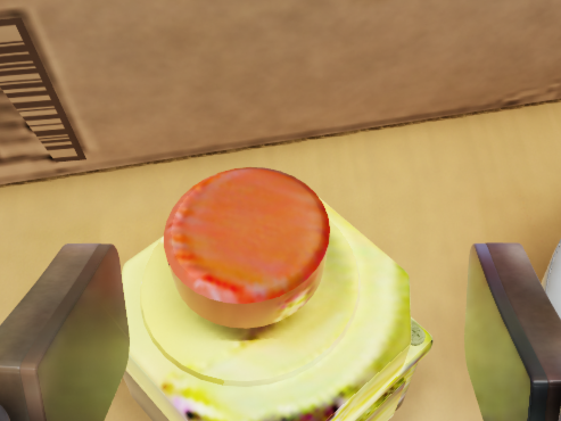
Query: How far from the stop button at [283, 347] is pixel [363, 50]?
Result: 13.6 centimeters
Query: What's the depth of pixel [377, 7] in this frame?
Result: 27.1 centimeters
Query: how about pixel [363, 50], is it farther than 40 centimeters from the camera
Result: no
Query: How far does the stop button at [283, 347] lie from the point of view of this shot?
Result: 19.5 centimeters
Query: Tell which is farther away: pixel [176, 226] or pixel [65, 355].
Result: pixel [176, 226]
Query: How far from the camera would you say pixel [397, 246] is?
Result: 29.5 centimeters
